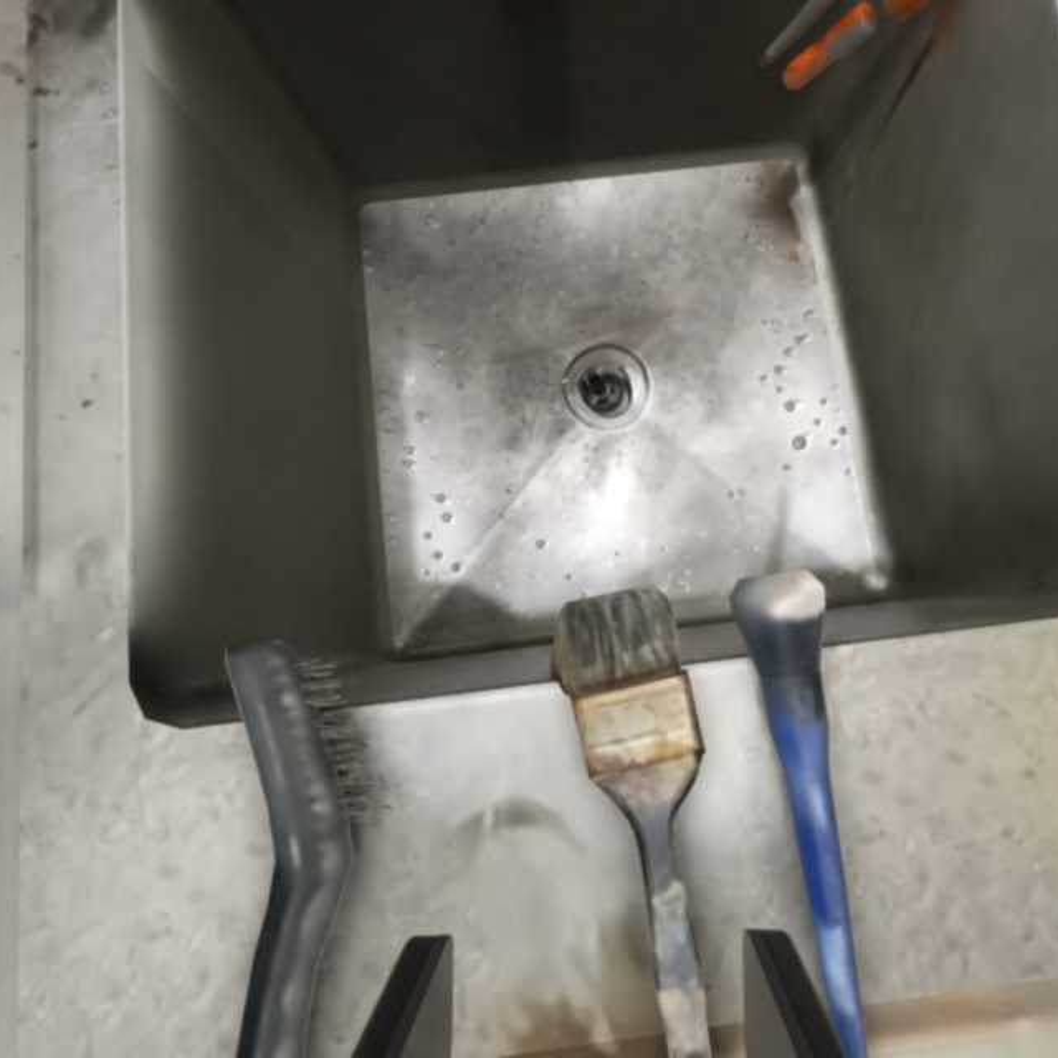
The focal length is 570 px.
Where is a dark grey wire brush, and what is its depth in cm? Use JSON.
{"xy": [314, 840], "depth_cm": 22.9}
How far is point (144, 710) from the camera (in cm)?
25.1
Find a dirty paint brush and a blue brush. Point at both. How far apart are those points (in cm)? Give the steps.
Dirty paint brush: at (640, 705), depth ≈ 23.8 cm
Blue brush: at (762, 605), depth ≈ 22.8 cm
Difference in the image plane ≈ 6.5 cm
Depth difference = 23.8 - 22.8 = 1.0 cm
Total distance = sqrt(difference in the image plane^2 + depth difference^2) = sqrt(6.5^2 + 1.0^2) = 6.6 cm
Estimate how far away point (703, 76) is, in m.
0.504
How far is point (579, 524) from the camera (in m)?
0.559
